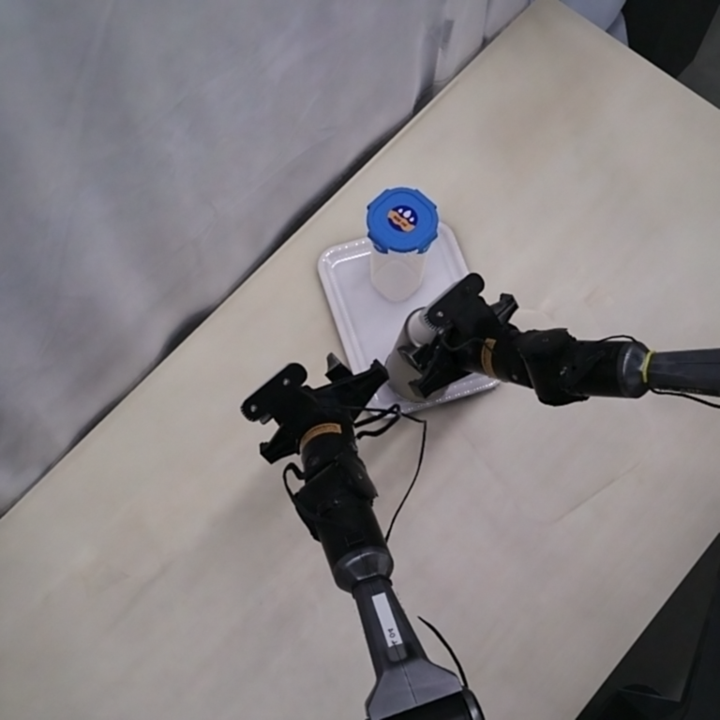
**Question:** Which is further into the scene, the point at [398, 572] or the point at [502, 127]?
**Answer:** point at [502, 127]

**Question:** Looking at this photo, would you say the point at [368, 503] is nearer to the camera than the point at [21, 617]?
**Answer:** yes

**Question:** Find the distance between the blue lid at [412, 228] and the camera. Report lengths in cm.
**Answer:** 135

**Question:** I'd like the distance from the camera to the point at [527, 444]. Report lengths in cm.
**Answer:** 143

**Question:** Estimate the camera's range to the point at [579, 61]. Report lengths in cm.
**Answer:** 166

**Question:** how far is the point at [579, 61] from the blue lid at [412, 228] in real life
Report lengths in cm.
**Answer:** 49

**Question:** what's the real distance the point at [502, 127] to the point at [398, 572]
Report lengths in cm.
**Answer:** 66

